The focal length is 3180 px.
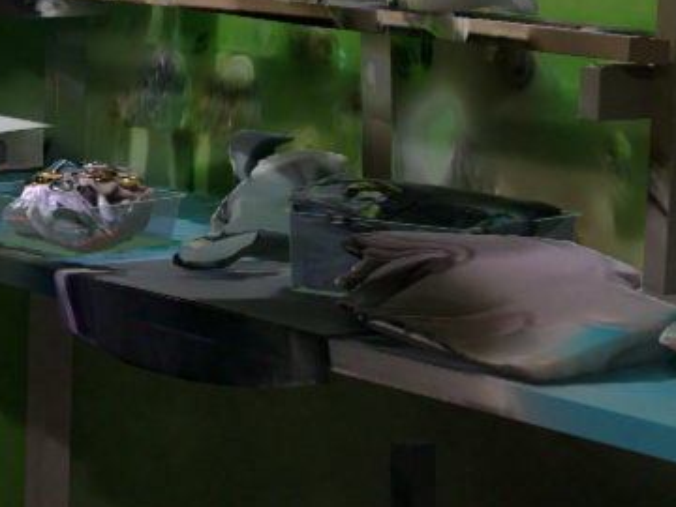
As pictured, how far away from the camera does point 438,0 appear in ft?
8.592

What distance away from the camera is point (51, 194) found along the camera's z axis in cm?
293.9

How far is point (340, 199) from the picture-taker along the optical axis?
2.740 meters

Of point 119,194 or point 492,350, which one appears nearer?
point 492,350

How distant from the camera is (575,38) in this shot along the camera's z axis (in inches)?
98.61

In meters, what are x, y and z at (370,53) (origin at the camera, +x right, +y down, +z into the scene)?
(0.031, -0.191, 3.039)

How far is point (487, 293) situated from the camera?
8.279ft

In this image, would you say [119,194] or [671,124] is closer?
[671,124]

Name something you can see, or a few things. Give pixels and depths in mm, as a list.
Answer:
- clear plastic tray [121, 226]: 2930 mm

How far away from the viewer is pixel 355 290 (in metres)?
2.564

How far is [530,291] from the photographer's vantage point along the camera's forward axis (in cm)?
251.8

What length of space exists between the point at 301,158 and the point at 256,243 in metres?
0.158

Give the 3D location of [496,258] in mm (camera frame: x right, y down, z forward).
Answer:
(129, 4, 2583)

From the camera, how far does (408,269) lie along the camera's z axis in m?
2.573

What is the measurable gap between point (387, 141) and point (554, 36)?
1.842 ft

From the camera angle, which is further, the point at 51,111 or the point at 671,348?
the point at 51,111

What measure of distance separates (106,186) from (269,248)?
0.543 ft

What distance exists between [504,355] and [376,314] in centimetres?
13.5
